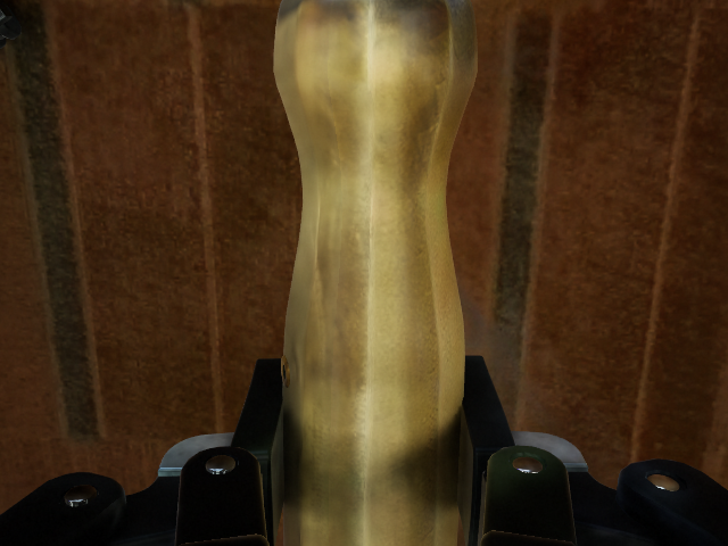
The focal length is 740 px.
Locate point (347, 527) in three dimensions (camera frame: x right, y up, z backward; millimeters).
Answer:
(-3, -45, -131)

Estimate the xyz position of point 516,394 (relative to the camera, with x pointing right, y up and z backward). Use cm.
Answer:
(21.8, -17.3, -105.6)

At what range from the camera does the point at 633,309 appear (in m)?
1.016

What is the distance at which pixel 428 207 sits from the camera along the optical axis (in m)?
0.120

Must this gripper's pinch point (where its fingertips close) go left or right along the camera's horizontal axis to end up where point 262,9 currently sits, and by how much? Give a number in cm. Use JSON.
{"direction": "left", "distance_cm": 12.3}

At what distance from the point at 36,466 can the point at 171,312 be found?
12.82 inches

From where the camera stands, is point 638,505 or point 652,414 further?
point 652,414

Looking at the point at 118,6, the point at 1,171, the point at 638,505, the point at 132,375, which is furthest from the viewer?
the point at 132,375

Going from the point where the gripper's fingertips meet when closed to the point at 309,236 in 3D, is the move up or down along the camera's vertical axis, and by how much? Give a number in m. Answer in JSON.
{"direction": "up", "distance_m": 0.033}

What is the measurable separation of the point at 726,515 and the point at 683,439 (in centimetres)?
108.9

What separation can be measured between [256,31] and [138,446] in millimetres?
607

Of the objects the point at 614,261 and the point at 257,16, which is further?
the point at 614,261

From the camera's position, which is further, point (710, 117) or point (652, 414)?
point (652, 414)

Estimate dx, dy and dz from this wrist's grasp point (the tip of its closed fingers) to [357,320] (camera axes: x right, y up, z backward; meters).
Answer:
(-0.002, 0.019, 0.039)

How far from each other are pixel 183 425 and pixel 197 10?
1.859 feet

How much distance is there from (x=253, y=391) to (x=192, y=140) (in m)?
0.840

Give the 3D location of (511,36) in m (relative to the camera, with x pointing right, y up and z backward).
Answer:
(0.179, 0.286, -0.898)

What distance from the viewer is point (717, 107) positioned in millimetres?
928

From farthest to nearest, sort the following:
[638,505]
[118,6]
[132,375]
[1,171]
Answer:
1. [132,375]
2. [1,171]
3. [118,6]
4. [638,505]

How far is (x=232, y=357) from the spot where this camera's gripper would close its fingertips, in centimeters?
89.7

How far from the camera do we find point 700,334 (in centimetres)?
102.9

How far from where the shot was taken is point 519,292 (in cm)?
100.6

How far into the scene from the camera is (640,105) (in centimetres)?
92.6

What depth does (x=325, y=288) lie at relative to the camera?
0.121 meters

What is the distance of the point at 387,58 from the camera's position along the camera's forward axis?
0.105m

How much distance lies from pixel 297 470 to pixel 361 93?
0.068 metres

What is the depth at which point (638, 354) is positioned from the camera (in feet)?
3.405
